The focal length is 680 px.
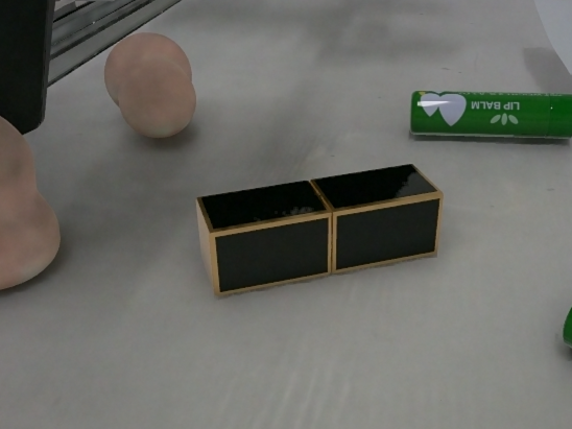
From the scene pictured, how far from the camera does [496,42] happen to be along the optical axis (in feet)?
1.395

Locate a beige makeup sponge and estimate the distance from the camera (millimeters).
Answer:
(150, 92), 285 millimeters

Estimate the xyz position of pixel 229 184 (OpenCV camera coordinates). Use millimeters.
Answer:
(-22, -12, 269)

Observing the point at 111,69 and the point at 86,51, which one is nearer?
the point at 111,69

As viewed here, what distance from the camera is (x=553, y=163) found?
27.7 cm

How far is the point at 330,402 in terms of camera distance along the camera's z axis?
0.167m

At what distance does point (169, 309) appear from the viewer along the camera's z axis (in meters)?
0.201

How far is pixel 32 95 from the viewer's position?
229mm

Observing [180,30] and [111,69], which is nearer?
[111,69]

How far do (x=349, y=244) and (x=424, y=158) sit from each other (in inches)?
3.60

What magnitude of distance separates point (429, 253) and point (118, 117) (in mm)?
181

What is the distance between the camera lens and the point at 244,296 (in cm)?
20.5

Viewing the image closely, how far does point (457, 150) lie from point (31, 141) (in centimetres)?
19.0

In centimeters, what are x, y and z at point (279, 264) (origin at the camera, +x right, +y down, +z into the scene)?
(-0.2, 1.5, 20.4)

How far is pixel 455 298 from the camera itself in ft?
0.662

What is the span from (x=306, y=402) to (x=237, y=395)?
0.057ft

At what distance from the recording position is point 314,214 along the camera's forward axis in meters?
0.200

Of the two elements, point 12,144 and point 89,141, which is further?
point 89,141
